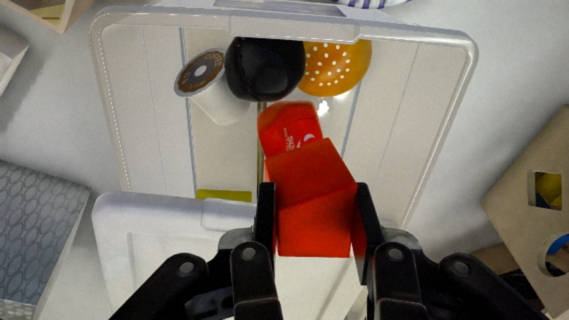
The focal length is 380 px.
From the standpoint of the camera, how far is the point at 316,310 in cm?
33.2

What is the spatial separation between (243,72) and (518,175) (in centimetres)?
31.6

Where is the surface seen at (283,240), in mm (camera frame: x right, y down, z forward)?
(-1, 33, 153)

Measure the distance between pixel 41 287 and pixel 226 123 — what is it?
0.20 m

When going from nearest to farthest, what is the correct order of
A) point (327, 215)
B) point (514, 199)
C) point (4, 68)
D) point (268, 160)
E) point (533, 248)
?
point (327, 215) < point (268, 160) < point (4, 68) < point (533, 248) < point (514, 199)

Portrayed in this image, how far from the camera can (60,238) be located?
33.8 cm

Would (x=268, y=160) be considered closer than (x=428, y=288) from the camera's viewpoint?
No

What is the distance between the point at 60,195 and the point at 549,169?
47.3 centimetres

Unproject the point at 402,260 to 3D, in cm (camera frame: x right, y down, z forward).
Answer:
(3.6, 3.0, 11.4)

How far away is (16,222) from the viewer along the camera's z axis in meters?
0.33

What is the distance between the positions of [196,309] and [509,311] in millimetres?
87

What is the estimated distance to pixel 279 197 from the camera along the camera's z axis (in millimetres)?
150

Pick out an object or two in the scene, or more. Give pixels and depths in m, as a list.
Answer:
- red block [300, 215]: 0.148 m
- coffee pod [225, 107]: 0.290 m

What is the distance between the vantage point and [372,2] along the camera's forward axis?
250mm

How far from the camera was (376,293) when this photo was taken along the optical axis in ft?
0.34

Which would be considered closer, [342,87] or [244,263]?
[244,263]

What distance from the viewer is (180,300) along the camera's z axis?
0.342 feet

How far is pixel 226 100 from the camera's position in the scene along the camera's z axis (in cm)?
28.7
